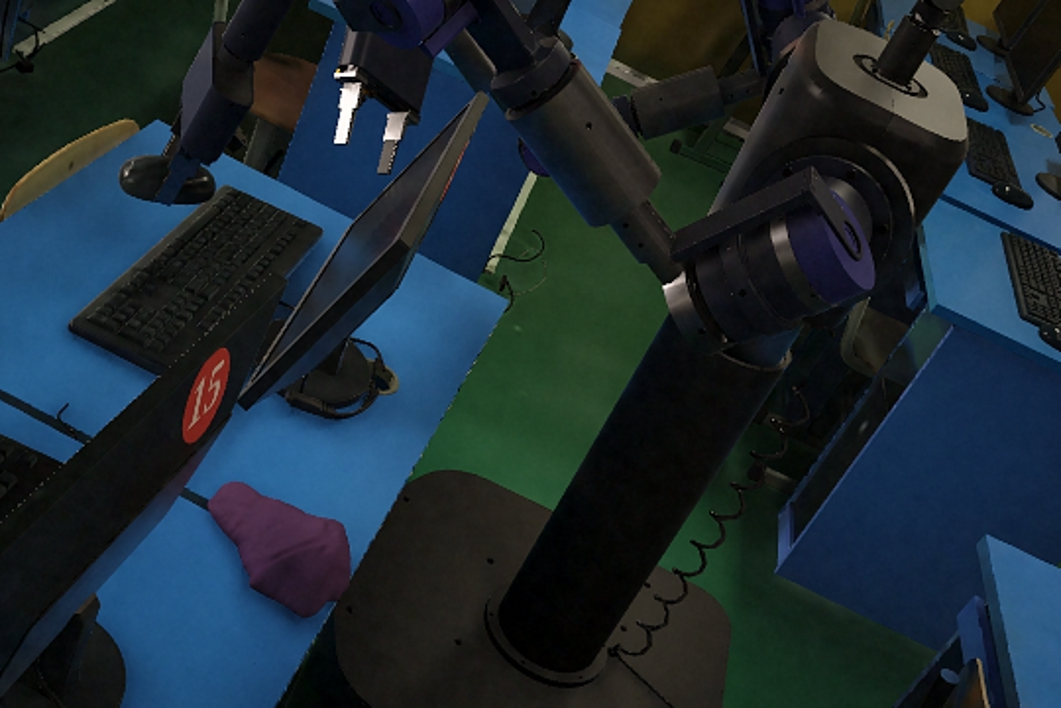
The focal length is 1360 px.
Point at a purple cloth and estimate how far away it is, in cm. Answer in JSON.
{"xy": [299, 575], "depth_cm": 134.6}
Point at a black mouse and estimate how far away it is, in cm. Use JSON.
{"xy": [134, 172], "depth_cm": 153.2}
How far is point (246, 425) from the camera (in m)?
1.569
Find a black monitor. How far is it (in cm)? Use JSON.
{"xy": [59, 565], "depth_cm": 92.7}
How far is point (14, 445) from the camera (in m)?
1.368
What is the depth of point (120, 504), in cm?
99.6
